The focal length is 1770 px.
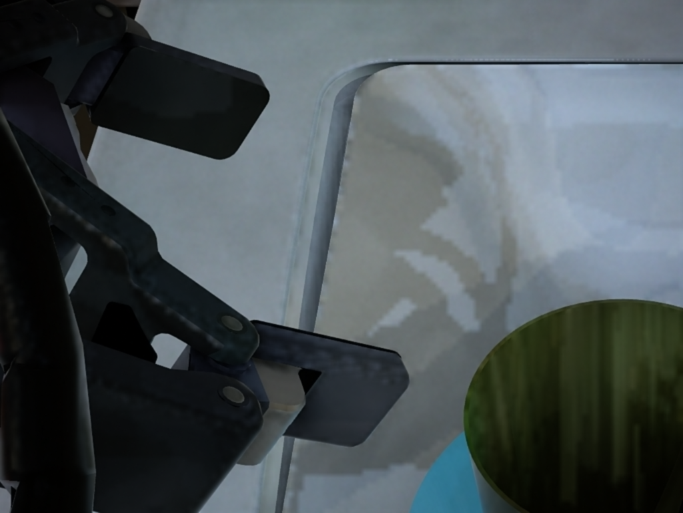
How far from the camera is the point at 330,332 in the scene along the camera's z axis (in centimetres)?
59.4

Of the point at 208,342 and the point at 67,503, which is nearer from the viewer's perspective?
the point at 67,503

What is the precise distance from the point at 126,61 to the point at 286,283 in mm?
236

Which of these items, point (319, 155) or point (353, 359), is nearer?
point (353, 359)

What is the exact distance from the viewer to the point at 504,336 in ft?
1.91

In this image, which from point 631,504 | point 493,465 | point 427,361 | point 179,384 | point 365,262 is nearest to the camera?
point 179,384

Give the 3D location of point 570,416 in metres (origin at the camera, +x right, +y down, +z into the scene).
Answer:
(0.061, 0.042, 0.469)

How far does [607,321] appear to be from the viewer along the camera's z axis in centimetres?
45.0

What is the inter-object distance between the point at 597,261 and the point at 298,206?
11.3 cm

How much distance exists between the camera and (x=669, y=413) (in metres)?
0.47

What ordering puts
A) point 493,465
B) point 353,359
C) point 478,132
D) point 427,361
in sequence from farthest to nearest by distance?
point 478,132 > point 427,361 > point 493,465 > point 353,359

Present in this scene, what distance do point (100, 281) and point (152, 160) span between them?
358 millimetres

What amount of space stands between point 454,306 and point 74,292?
29.3cm

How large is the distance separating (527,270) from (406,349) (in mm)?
53

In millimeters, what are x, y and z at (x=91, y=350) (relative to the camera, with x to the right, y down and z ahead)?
(-40, 15, 287)

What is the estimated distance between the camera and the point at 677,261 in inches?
23.54

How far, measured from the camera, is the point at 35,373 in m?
0.20

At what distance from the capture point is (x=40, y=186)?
0.31 metres

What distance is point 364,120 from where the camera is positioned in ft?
2.21

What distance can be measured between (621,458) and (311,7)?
30.8cm

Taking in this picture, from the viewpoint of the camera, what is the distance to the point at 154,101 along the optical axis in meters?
0.40

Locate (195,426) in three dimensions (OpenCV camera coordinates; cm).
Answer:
(-2.4, 2.8, 29.0)

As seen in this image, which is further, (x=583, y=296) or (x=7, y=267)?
(x=583, y=296)
